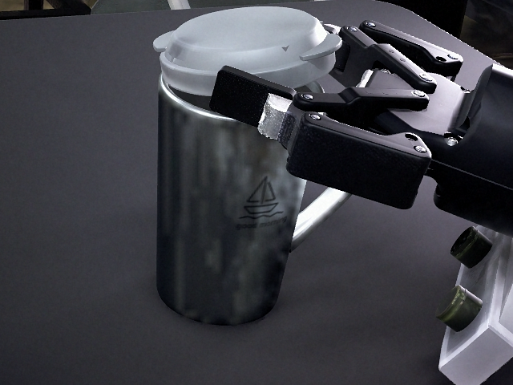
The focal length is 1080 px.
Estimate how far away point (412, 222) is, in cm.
70.2
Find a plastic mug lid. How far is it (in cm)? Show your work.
Position in the image: (217, 37)
Edge pixels: (159, 57), (342, 41)
Size in the image = √((342 − 159)² + (57 − 41)²) = 184 px
Physical size ≈ 8.9 cm
Depth = focal length × physical size ÷ size in the image = 1080 × 8.9 ÷ 184 = 52.2 cm
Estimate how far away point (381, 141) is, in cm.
46.4
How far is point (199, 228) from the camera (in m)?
0.544
